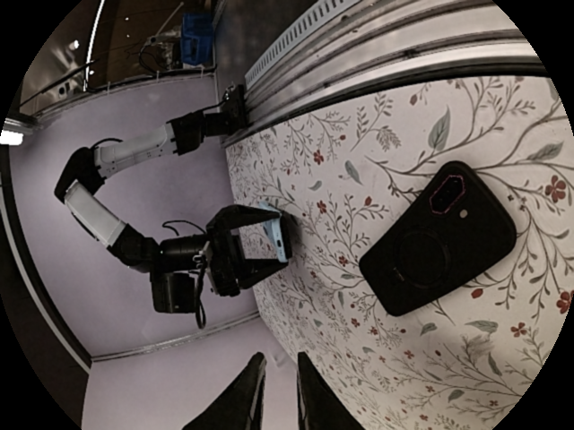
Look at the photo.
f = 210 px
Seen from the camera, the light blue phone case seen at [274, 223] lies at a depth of 11 inches.
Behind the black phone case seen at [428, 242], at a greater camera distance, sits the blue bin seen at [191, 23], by 13 inches.
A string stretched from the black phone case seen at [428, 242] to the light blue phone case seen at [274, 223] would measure 8 inches.
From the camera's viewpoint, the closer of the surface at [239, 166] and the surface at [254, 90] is the surface at [254, 90].
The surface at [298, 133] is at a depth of 10 inches.
